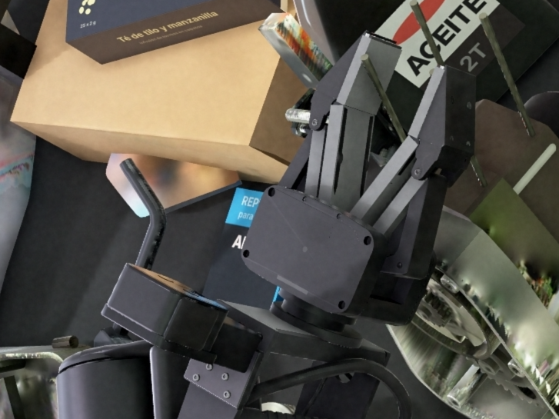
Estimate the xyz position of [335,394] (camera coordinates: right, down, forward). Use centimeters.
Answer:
(3.0, 9.8, 116.3)

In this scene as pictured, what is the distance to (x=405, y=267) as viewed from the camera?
1.083 m

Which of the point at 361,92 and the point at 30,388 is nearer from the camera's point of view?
the point at 361,92

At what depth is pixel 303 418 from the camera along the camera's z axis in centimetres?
114.0

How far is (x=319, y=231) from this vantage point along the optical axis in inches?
43.18

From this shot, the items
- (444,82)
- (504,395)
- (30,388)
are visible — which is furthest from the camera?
(30,388)

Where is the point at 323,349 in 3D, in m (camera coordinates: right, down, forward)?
(0.022, 0.070, 1.107)

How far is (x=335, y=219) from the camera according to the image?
3.582 ft

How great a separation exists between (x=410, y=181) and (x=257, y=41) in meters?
0.367

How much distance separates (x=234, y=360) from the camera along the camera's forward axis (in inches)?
42.02

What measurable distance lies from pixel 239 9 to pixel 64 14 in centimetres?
17.3

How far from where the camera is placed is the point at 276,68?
55.80 inches

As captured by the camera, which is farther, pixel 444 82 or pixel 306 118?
pixel 306 118

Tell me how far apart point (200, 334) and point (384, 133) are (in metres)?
0.197

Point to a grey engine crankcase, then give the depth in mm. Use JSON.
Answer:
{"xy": [550, 320], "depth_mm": 1170}

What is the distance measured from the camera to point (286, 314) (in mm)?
1113

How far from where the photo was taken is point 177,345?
102.6 cm

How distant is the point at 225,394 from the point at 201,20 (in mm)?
418
